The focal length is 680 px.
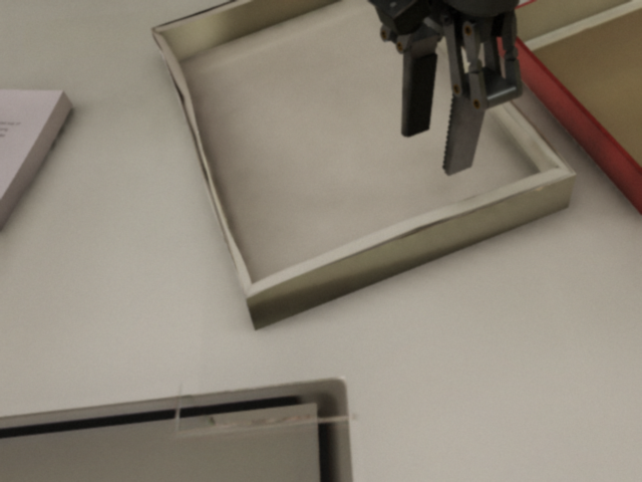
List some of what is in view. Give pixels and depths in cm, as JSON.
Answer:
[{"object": "grey cable port cover", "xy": [307, 391], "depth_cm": 49.5}]

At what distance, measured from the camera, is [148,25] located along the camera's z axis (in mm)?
801

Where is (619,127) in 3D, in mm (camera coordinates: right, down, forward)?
(258, -98, 587)

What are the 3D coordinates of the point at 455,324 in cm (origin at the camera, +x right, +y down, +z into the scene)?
(10.1, 6.2, 50.7)

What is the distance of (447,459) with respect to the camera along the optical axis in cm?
45.0

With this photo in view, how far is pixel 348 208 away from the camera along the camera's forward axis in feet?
1.917

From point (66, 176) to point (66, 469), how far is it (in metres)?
0.302

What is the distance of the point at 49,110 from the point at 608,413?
583mm

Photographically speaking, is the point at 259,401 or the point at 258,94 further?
the point at 258,94

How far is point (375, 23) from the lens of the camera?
2.380 feet

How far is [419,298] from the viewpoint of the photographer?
52.5 cm

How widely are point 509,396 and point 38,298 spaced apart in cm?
39.8

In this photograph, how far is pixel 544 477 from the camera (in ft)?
1.422

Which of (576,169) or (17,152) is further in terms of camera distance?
(17,152)

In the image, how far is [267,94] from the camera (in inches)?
27.09

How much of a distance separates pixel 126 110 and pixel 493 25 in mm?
441

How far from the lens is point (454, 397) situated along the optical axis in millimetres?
474

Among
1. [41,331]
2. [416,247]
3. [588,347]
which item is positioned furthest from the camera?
[41,331]
